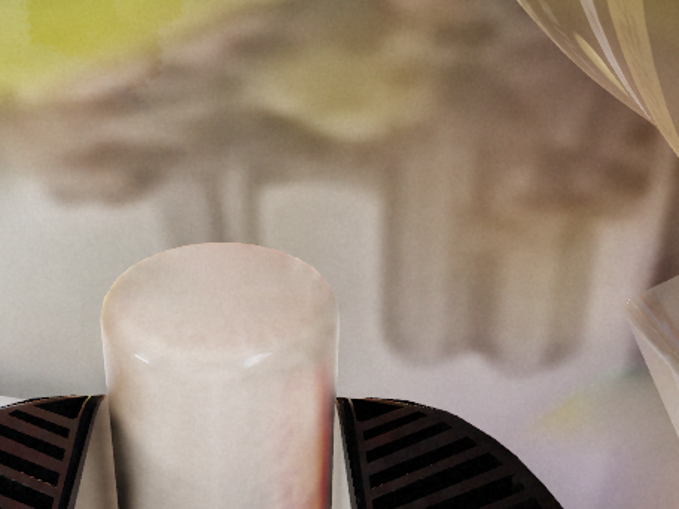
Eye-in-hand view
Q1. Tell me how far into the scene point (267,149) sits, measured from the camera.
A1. 19 centimetres

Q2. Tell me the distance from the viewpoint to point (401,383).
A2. 23 centimetres

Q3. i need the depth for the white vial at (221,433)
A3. 9 centimetres

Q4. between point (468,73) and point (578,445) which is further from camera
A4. point (578,445)

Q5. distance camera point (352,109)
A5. 19 centimetres

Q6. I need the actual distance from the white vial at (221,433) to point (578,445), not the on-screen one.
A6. 16 centimetres

